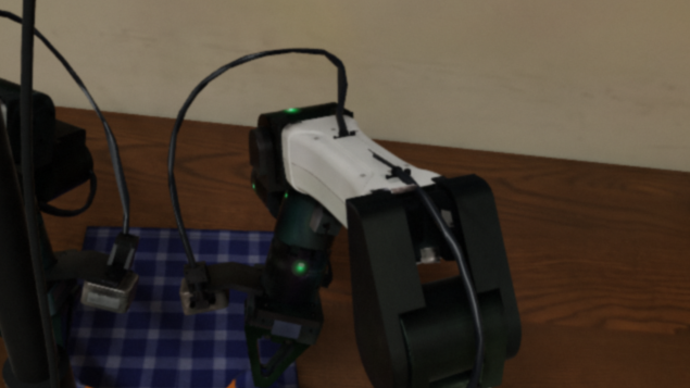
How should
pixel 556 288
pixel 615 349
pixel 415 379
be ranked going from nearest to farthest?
1. pixel 415 379
2. pixel 615 349
3. pixel 556 288

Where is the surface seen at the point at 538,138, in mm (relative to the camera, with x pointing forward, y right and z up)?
(1257, 316, 90)

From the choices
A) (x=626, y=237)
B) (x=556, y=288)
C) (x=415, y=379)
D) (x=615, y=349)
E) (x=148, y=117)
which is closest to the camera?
(x=415, y=379)

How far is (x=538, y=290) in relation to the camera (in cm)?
106.3

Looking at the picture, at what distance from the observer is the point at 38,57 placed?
119.2 cm

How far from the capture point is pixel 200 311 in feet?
2.376

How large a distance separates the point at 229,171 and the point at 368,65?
0.263 metres

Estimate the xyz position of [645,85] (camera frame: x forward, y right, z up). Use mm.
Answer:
(1179, 463, 167)

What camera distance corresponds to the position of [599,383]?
3.144 ft

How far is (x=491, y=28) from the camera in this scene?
112.5cm

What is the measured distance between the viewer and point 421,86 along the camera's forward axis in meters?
1.198

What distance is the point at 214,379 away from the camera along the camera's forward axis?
35.68 inches

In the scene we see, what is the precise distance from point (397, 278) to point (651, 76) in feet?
2.827

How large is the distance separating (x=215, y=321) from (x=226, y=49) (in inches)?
16.65

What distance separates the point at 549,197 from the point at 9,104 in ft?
2.724

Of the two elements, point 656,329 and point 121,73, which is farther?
point 121,73

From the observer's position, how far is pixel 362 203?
0.467 meters

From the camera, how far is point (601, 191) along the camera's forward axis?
48.47 inches

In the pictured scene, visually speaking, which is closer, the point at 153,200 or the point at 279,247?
the point at 279,247

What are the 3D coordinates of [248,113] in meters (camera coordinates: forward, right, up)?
(1.247, -0.153, 0.128)

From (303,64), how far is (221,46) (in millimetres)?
124

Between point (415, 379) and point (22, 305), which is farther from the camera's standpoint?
point (415, 379)

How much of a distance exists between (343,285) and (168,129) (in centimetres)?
40.7
